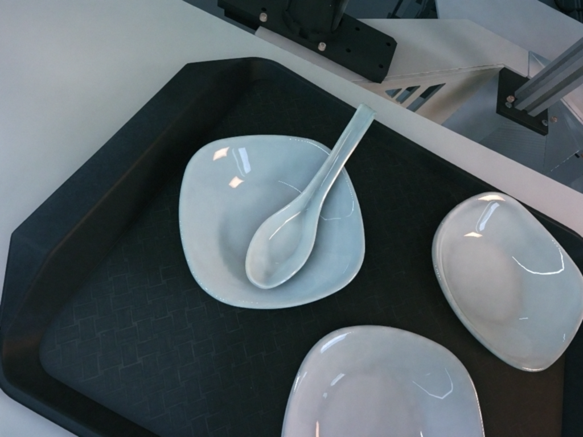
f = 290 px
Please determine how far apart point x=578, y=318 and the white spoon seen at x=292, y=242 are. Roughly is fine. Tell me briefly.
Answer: Straight line: 9 inches.
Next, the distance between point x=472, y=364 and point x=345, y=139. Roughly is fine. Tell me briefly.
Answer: Close to 8 inches.
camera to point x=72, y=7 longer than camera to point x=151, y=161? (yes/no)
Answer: yes
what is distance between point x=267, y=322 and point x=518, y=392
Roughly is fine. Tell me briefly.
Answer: Just about 8 inches.
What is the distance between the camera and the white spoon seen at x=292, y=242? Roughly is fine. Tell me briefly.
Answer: 8 inches.
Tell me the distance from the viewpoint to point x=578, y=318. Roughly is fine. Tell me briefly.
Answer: About 9 inches from the camera.
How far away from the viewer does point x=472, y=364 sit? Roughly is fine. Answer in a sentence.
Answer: It's 9 inches away.
